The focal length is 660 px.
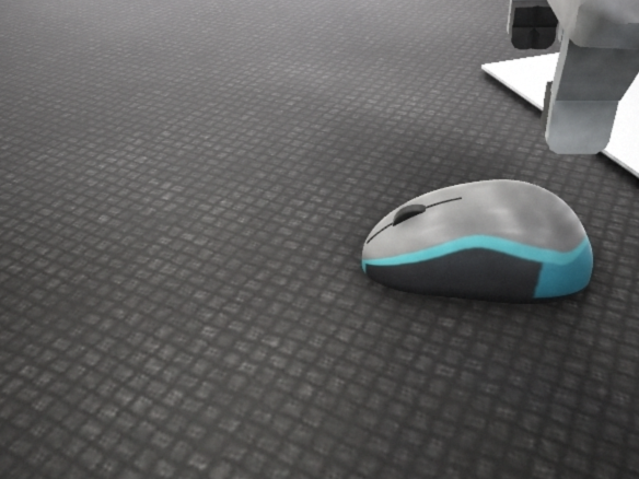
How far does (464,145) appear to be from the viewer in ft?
1.253

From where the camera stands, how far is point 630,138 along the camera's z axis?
0.366m

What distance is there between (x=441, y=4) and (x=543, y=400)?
473 millimetres

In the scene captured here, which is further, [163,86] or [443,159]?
[163,86]

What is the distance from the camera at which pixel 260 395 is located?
0.766 feet

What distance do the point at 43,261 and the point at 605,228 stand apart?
263 millimetres

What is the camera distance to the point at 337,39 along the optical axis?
54.3 centimetres

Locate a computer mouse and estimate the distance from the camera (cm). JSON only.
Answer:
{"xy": [527, 252], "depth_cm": 25.5}

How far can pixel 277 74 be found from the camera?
484mm

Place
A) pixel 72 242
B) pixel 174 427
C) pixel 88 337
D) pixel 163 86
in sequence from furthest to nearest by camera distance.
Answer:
pixel 163 86 → pixel 72 242 → pixel 88 337 → pixel 174 427

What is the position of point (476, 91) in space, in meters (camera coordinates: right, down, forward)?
(0.106, -0.100, 0.446)

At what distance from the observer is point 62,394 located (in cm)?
23.7

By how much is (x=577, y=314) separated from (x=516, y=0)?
0.131 metres

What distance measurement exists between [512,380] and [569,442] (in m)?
0.029

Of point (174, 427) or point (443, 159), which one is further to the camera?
point (443, 159)

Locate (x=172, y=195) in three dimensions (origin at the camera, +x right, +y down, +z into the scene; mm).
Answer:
(-79, -24, 349)

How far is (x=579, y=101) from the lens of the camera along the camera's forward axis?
191mm

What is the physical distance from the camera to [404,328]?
259 millimetres
